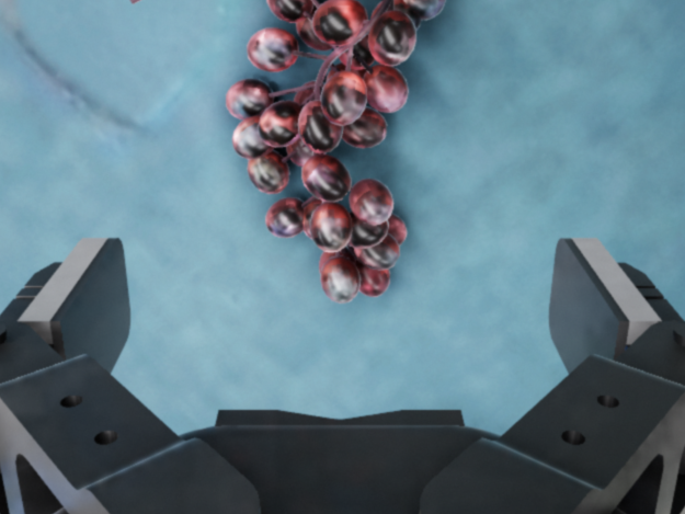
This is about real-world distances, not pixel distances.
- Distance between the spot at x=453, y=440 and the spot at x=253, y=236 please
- 24.7 cm
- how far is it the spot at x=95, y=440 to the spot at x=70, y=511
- 0.8 cm
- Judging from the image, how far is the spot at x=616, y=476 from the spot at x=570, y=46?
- 25.3 cm
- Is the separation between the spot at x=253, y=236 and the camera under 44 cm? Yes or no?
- Yes
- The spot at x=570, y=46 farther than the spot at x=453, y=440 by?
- 20.9 cm
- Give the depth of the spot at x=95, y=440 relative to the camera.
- 8.7 cm
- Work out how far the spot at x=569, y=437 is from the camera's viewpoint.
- 8.8 cm
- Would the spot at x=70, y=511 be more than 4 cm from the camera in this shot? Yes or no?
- Yes
